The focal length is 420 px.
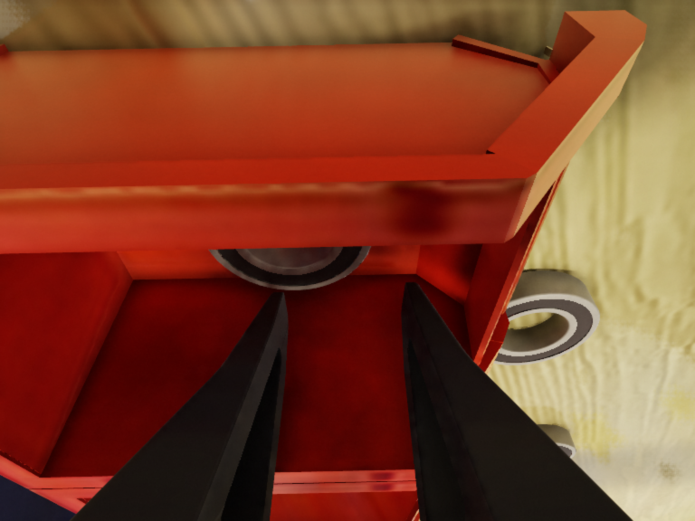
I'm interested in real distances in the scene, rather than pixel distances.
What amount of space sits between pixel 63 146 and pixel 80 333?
87mm

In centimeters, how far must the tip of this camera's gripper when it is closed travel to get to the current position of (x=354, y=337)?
3.3

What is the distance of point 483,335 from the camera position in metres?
0.13

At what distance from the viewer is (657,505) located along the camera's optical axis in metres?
0.45

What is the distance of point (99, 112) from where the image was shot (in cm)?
8.0

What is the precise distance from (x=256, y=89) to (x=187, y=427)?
0.07 m

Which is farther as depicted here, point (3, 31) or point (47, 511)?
point (47, 511)

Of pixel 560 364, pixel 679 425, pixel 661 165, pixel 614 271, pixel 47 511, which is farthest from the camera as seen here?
pixel 679 425

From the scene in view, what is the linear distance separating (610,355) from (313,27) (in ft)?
0.71

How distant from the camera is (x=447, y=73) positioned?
9.2cm

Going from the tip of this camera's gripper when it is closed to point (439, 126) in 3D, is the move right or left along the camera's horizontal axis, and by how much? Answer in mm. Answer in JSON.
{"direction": "right", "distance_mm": 17}

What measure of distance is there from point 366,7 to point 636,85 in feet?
0.26

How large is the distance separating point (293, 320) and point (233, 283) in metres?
0.03

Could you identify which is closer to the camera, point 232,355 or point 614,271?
point 232,355

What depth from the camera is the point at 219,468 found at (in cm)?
6.4

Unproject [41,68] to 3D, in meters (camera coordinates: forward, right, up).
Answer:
(0.098, -0.072, 0.045)

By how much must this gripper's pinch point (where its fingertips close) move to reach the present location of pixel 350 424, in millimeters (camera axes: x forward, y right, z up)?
(8, 2, -39)

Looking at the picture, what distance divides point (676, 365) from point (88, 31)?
298 mm

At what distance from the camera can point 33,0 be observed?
0.324ft

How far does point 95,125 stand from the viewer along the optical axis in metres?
0.08

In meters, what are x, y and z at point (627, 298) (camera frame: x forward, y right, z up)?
(0.185, 0.124, -0.017)

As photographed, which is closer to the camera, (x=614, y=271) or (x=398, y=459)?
(x=398, y=459)

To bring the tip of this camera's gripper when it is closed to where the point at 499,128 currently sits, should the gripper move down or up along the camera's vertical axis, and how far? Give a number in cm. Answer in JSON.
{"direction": "up", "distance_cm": 3.5}

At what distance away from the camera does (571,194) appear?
0.14 metres

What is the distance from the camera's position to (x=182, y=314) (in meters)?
0.15

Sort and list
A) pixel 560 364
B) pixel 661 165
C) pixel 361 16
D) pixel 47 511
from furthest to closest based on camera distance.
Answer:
1. pixel 47 511
2. pixel 560 364
3. pixel 661 165
4. pixel 361 16

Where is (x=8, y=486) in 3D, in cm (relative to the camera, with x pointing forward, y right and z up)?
(23.7, -19.2, -12.8)
